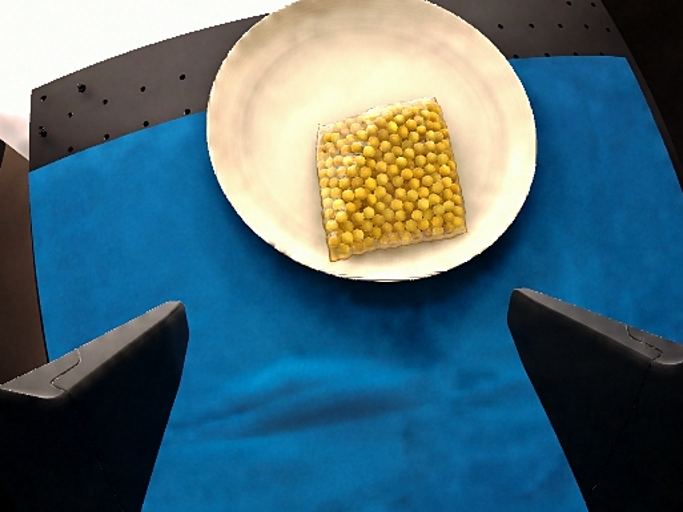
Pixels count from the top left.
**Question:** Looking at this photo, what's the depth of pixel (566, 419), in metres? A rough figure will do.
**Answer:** 0.08 metres

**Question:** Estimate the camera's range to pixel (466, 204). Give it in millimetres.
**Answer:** 260 millimetres

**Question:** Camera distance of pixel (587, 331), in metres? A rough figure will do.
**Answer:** 0.08 metres

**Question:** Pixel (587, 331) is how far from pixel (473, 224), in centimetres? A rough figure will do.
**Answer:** 18 centimetres

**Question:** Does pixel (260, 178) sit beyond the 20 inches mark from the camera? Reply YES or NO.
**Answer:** NO

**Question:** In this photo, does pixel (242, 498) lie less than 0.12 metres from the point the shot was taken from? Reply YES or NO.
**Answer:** NO

